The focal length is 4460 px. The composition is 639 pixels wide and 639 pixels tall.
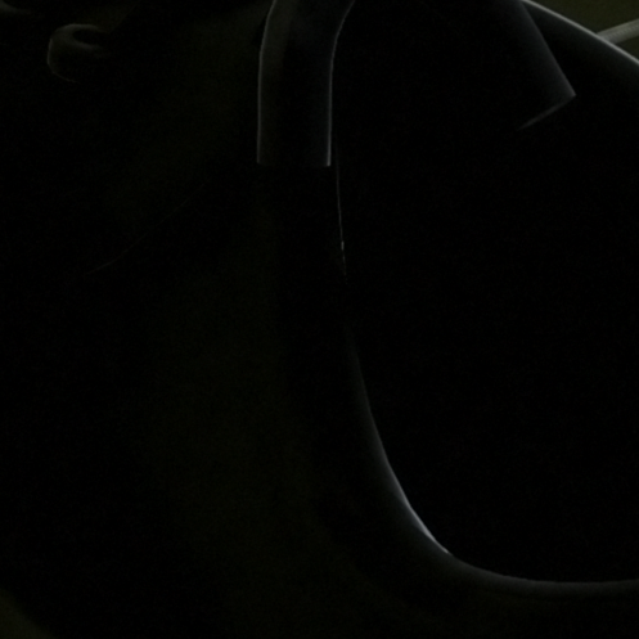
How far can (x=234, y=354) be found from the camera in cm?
44.6

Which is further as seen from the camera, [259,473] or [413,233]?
[413,233]

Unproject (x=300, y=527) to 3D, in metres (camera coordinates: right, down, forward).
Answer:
(-0.002, 0.020, 0.431)

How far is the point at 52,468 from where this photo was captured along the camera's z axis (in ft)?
1.533

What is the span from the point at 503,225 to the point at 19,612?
0.274 ft

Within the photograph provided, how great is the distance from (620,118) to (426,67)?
0.039 metres

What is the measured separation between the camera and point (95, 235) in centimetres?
46.3

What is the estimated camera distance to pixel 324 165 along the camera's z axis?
0.438 m

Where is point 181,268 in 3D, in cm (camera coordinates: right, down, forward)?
(-1.4, -0.5, 45.4)

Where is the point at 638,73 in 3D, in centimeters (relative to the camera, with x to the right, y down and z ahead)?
(3.3, -2.5, 45.9)

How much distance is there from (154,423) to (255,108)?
0.034 metres

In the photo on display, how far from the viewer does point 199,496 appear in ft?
1.459

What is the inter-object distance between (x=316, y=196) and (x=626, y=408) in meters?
0.060

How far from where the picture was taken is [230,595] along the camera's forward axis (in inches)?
17.17

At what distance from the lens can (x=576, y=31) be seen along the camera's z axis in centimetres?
45.6

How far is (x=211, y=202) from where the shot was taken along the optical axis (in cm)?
45.1

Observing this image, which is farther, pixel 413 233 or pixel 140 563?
pixel 413 233

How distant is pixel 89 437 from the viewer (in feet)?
1.517

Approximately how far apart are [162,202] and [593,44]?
4.7 centimetres
